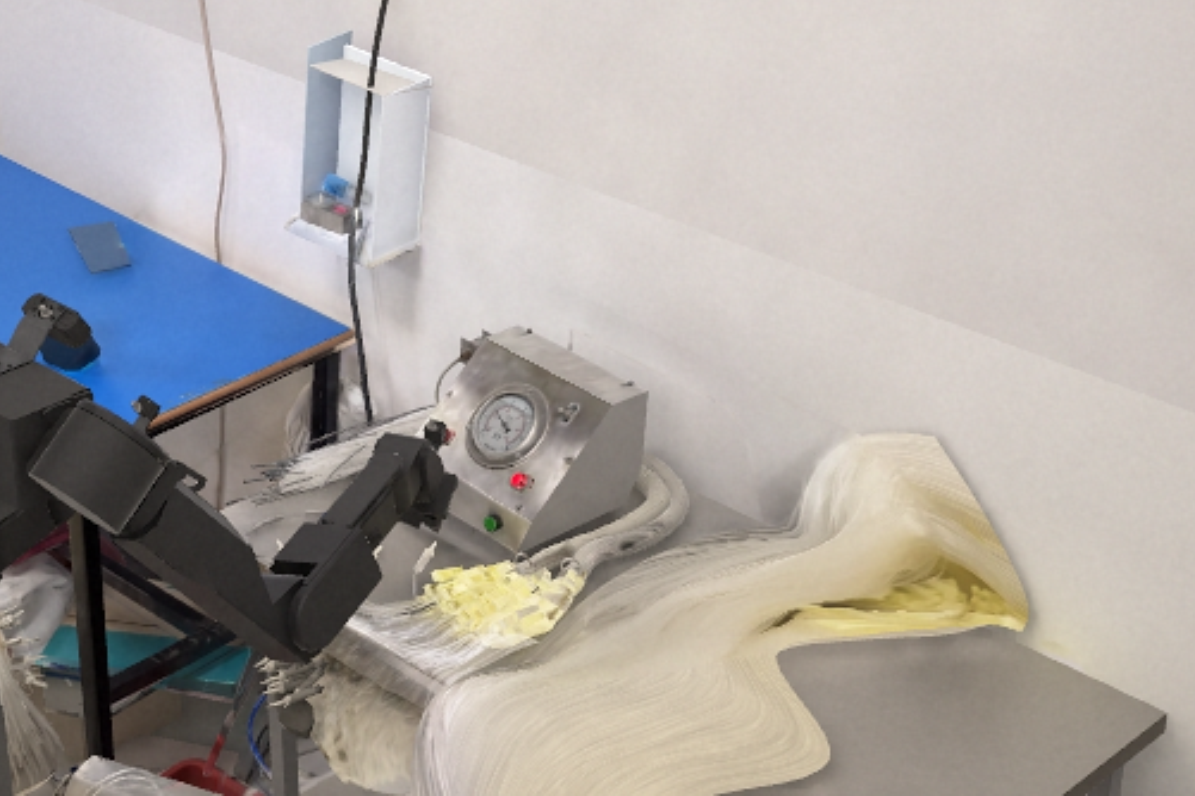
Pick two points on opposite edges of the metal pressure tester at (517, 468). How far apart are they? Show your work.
Actual span ~ 29.8 cm
Edges: (485, 533), (577, 353)
Apparent span = sqrt((577 - 485)**2 + (533 - 353)**2) = 202 px
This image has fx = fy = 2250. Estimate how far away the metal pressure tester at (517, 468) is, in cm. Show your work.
Distance = focal length * actual span / apparent span = 2250 * 29.8 / 202 = 331.9 cm
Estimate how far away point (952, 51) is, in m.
2.701
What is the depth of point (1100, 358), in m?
2.664
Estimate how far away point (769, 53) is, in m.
2.927
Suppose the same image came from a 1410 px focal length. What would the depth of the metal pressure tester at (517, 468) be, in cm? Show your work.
Distance = focal length * actual span / apparent span = 1410 * 29.8 / 202 = 208.0 cm
